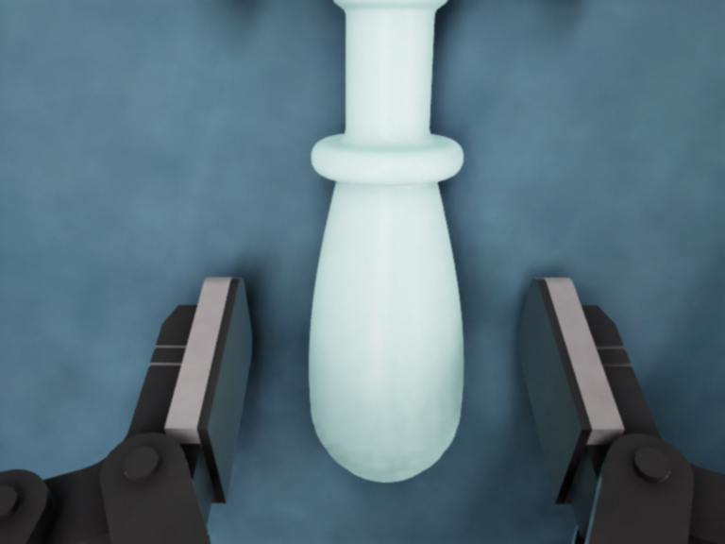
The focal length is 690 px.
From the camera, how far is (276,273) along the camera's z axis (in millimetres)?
148

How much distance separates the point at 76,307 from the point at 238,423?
0.048 meters

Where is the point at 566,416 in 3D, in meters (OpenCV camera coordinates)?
(0.034, 0.024, 0.113)

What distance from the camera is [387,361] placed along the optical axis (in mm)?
119

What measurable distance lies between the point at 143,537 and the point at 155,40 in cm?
9.1

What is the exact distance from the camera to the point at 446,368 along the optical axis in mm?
125

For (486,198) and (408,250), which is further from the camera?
(486,198)

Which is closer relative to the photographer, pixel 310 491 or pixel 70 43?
pixel 70 43

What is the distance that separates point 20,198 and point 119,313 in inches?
1.23

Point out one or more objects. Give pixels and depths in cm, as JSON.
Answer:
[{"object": "green toy hammer", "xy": [406, 254], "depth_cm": 11.7}]

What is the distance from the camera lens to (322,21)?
0.133m

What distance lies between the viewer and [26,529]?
92 millimetres

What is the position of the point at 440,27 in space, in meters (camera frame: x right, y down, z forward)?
(0.015, -0.047, 0.133)

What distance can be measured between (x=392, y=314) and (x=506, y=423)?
0.190ft

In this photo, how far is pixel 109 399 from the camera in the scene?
0.517 feet

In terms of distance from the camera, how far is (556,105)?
13.8 cm

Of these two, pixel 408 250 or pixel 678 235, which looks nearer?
pixel 408 250

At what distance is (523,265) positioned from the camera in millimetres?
148
